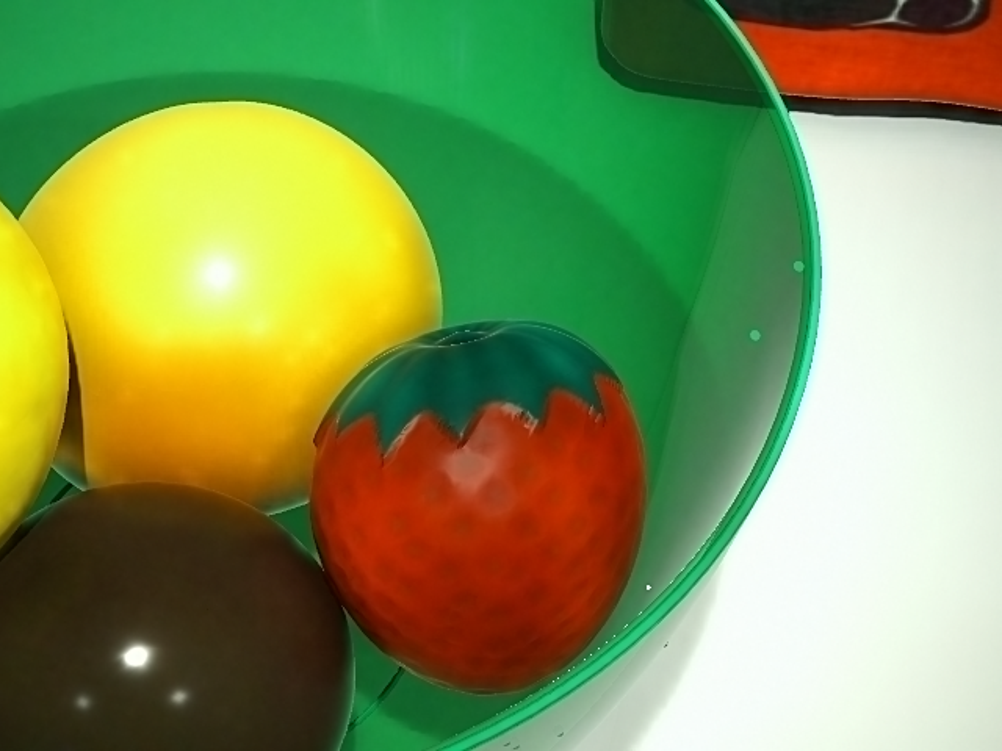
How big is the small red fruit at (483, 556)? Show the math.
Actual size ≈ 4.6 cm
Opposite edges: (464, 323), (495, 695)
Size in the image = √((495 - 464)² + (695 - 323)²) = 373 px
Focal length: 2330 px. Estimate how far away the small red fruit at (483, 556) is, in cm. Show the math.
Depth = focal length · actual size / size in the image = 2330 · 4.6 / 373 = 28.7 cm
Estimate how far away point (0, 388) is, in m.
0.268
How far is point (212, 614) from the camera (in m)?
0.274
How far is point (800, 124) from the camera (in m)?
0.390
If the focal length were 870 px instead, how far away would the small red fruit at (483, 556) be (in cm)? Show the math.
Depth = focal length · actual size / size in the image = 870 · 4.6 / 373 = 10.7 cm
